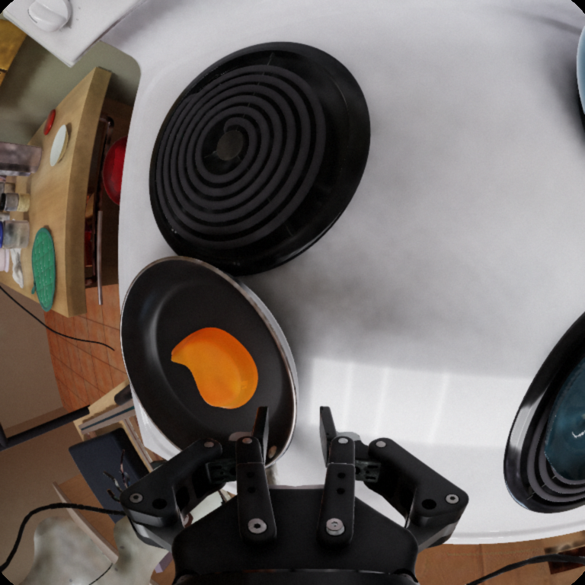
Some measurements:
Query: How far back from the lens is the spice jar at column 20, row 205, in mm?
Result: Approx. 482 mm
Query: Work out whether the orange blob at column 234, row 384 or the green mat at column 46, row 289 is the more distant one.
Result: The green mat
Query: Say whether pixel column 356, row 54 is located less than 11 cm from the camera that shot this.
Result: No
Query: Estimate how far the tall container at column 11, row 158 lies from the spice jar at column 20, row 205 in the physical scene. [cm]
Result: Approx. 14.7 cm
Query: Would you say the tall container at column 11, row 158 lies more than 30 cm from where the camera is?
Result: Yes
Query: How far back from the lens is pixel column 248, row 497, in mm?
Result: Approx. 80 mm
